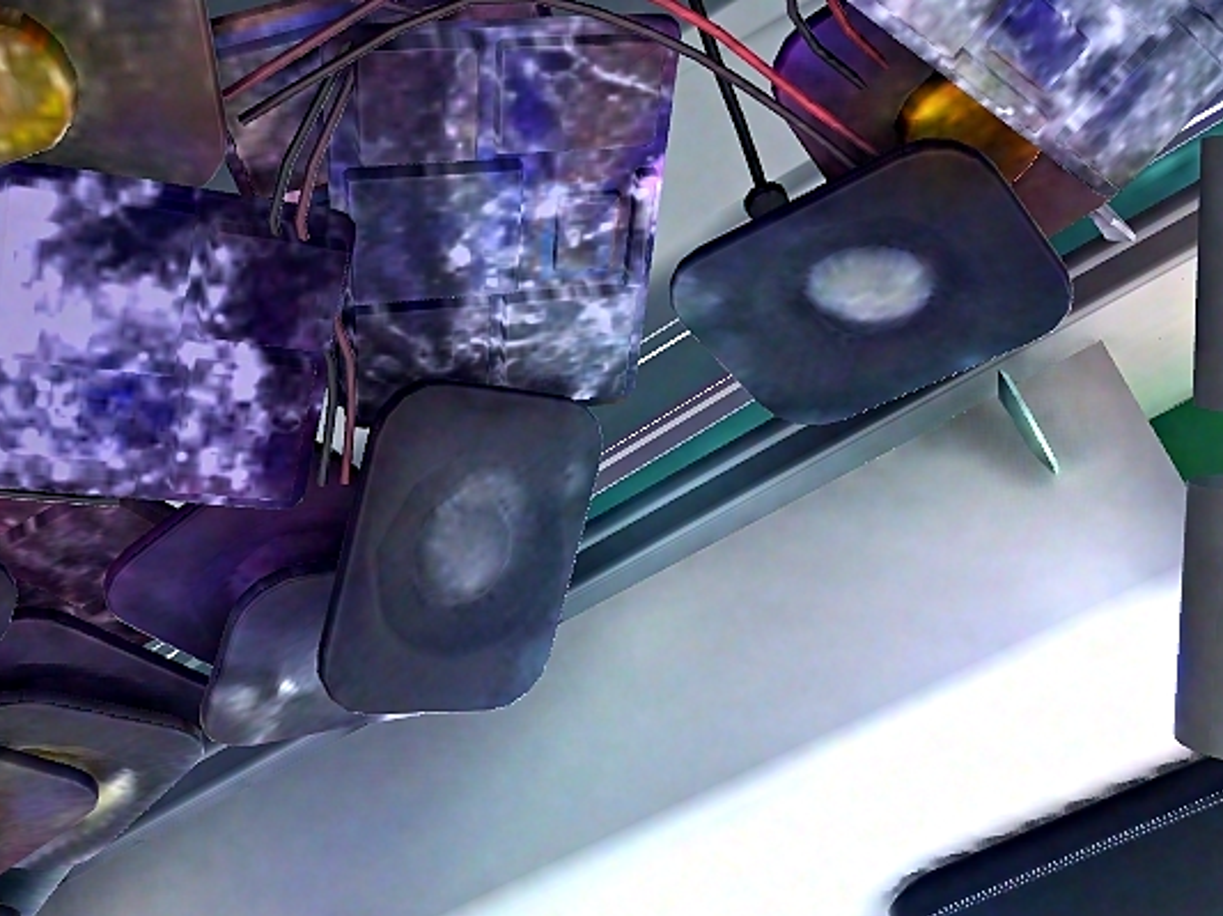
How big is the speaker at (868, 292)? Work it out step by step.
True size ≈ 4.8 cm
Edges: (723, 366), (1027, 212)
Apparent size = √((1027 - 723)² + (366 - 212)²) = 341 px
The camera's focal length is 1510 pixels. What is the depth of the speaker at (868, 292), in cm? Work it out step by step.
Depth = focal length · true size / apparent size = 1510 · 4.8 / 341 = 21.3 cm
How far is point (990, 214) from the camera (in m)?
0.192
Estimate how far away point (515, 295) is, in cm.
20.4
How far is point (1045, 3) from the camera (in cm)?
17.8
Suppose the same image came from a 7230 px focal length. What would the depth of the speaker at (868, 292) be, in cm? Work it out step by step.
Depth = focal length · true size / apparent size = 7230 · 4.8 / 341 = 101.8 cm
